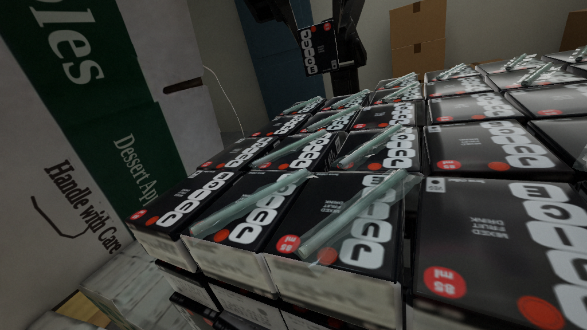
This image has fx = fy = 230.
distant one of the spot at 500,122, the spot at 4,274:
The spot at 4,274.
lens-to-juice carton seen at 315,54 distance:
308 mm.
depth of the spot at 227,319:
140 mm.
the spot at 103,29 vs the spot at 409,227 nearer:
The spot at 409,227.
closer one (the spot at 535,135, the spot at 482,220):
The spot at 482,220.
